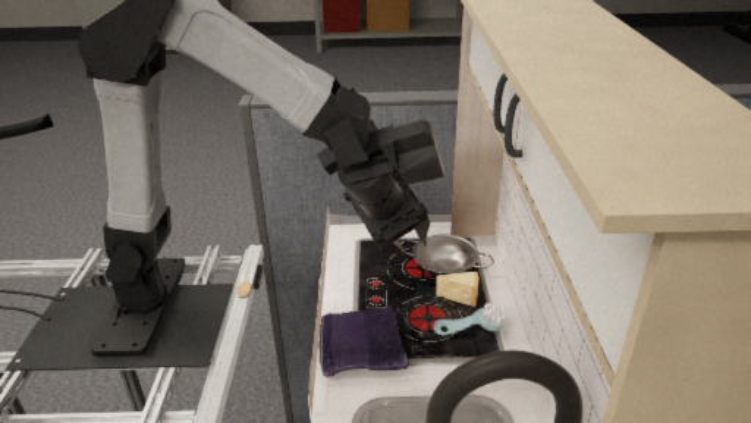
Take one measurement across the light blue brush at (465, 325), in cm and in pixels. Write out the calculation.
Real span ≈ 9.1 cm
Opposite edges: (440, 334), (503, 312)
Span in pixels = sqrt((503 - 440)^2 + (334 - 312)^2) = 67 px
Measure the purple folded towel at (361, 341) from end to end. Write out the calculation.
Real span ≈ 10.5 cm
Opposite edges: (318, 346), (400, 337)
Span in pixels = sqrt((400 - 318)^2 + (346 - 337)^2) = 82 px
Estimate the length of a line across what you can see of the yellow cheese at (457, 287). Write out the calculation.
Real span ≈ 4.2 cm
Opposite edges: (457, 273), (457, 302)
Span in pixels = 302 - 273 = 29 px
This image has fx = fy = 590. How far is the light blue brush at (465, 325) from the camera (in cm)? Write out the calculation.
Distance from the camera = focal length * real span / span in pixels = 590 * 9.1 / 67 = 80.1 cm
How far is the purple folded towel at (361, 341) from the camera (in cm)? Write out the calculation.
Distance from the camera = focal length * real span / span in pixels = 590 * 10.5 / 82 = 75.5 cm
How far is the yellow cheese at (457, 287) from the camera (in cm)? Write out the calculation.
Distance from the camera = focal length * real span / span in pixels = 590 * 4.2 / 29 = 85.4 cm
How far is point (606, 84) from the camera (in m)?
0.35
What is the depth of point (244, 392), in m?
1.52
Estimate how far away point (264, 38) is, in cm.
63.7
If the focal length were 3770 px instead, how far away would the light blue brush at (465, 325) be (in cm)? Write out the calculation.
Distance from the camera = focal length * real span / span in pixels = 3770 * 9.1 / 67 = 512.0 cm
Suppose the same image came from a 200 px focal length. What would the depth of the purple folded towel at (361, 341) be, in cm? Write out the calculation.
Distance from the camera = focal length * real span / span in pixels = 200 * 10.5 / 82 = 25.6 cm
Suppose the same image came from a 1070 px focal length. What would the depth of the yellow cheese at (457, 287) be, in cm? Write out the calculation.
Distance from the camera = focal length * real span / span in pixels = 1070 * 4.2 / 29 = 155.0 cm
